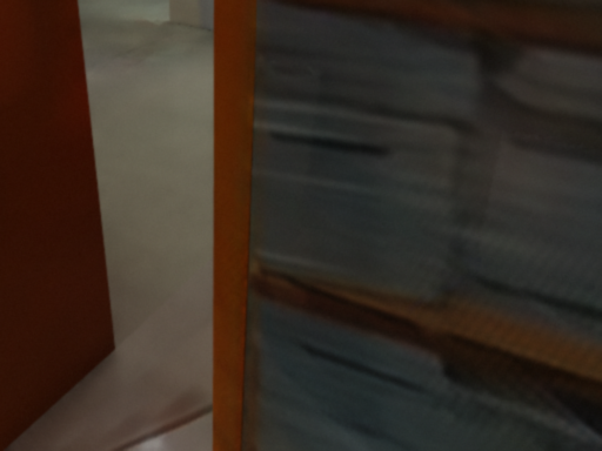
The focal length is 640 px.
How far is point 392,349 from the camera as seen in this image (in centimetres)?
52.3

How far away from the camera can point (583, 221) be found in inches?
16.06

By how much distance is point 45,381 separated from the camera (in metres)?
1.104

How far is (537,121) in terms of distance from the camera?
0.391 meters

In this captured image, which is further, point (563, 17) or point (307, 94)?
point (307, 94)

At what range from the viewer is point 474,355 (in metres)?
0.492

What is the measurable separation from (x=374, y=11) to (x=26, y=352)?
0.874 metres

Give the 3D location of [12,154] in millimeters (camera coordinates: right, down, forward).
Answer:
(-401, -99, 890)

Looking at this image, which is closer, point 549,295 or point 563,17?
point 563,17

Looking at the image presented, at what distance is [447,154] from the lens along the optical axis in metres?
0.425

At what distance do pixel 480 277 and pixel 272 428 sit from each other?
0.943 feet

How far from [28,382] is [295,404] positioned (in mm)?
649

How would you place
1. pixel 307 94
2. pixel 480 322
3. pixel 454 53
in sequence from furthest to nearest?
pixel 480 322 → pixel 307 94 → pixel 454 53

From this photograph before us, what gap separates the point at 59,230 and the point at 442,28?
80.2 cm

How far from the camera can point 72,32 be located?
0.924 metres

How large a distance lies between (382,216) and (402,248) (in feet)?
0.094

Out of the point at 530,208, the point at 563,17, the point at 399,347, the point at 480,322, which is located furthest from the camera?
the point at 399,347

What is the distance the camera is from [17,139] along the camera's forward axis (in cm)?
89.0

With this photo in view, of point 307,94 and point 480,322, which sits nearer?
point 307,94

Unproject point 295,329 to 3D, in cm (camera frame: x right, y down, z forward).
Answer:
(-0.5, 9.1, 55.8)

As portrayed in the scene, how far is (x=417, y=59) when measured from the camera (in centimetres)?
40.3

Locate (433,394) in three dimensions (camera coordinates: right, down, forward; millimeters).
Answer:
(109, 139, 528)

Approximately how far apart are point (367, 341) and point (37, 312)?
69.7 centimetres
